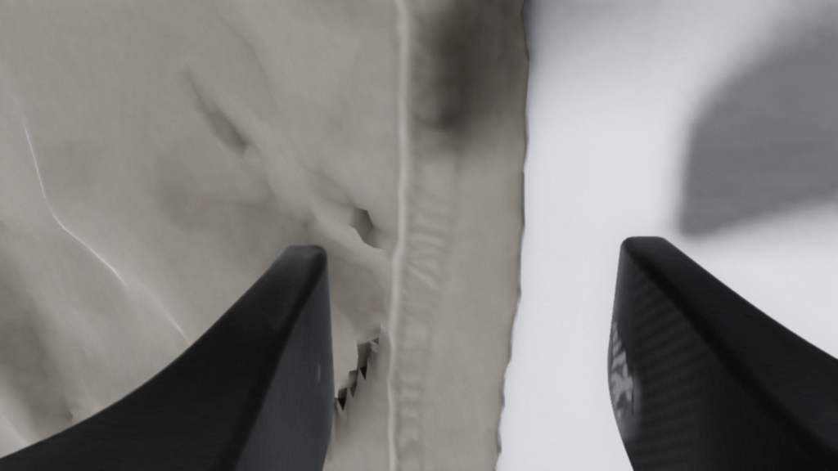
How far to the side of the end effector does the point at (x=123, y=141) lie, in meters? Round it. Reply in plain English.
The horizontal offset in the image from the tool tip to the point at (x=123, y=141) is 0.06 metres to the left.

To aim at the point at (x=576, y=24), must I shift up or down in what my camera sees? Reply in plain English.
Going by the hand-eye camera, the hand must shift toward the point at (x=576, y=24) up.

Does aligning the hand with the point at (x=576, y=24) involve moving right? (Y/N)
Y

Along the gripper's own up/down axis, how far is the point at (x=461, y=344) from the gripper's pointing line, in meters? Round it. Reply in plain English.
The tool-frame vertical offset from the gripper line to the point at (x=461, y=344) comes out to 0.03 metres down.

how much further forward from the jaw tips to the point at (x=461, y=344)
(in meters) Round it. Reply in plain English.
The gripper's remaining advance to be level with the point at (x=461, y=344) is 0.03 metres.

